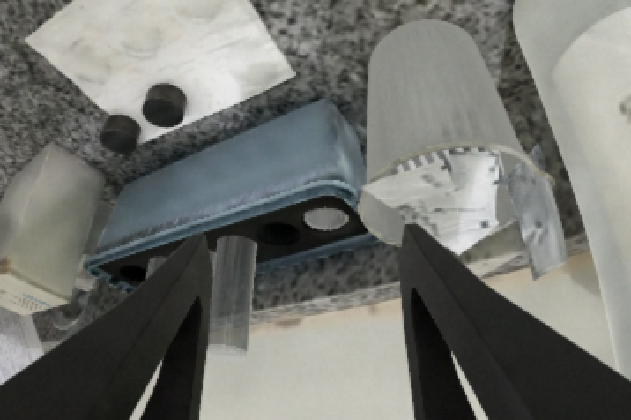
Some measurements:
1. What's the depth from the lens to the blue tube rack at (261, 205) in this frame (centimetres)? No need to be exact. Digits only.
24
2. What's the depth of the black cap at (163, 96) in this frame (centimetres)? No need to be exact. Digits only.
26
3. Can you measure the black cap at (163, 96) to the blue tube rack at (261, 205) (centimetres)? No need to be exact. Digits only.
9
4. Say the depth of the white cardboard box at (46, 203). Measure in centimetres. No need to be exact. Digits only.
30
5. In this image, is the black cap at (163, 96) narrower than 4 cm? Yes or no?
Yes.
